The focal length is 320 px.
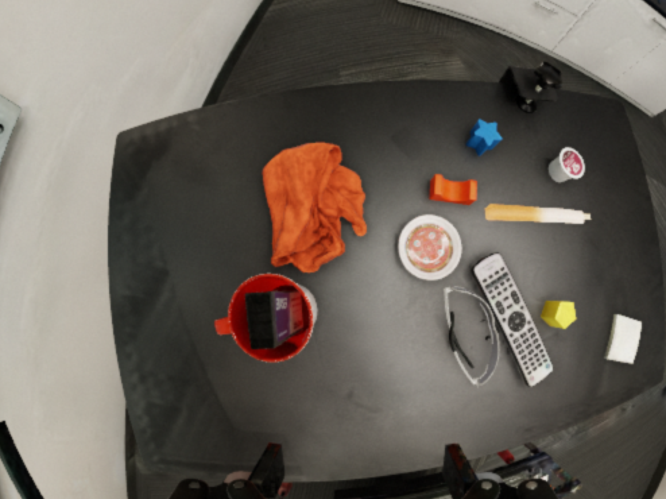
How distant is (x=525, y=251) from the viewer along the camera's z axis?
1.350ft

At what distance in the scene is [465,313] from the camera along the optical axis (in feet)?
1.34

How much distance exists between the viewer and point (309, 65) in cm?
137.3

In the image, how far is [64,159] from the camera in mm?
653

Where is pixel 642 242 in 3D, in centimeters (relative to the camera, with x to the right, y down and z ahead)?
(56.7, -1.6, 39.5)

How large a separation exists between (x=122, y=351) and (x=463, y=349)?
530 millimetres

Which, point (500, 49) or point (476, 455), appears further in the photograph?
point (500, 49)

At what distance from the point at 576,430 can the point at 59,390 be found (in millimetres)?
2226

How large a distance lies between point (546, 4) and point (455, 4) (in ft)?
1.63

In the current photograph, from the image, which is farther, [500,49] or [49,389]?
[500,49]

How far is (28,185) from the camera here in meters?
0.55

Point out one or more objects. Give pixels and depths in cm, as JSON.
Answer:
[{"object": "black eraser", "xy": [271, 308], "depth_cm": 28.9}, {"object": "clear safety glasses", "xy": [484, 378], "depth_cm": 38.3}, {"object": "remote control", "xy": [498, 297], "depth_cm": 38.7}, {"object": "small dish", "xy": [438, 242], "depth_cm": 41.7}, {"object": "orange cloth", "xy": [332, 190], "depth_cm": 42.7}]

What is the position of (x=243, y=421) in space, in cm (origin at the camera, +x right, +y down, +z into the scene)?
(-13.6, 24.8, 41.1)

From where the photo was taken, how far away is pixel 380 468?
390 mm

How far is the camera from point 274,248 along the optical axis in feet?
1.36

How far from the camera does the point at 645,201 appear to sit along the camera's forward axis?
40.2 centimetres

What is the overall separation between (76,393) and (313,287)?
3.585 ft

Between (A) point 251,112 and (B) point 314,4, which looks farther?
(B) point 314,4
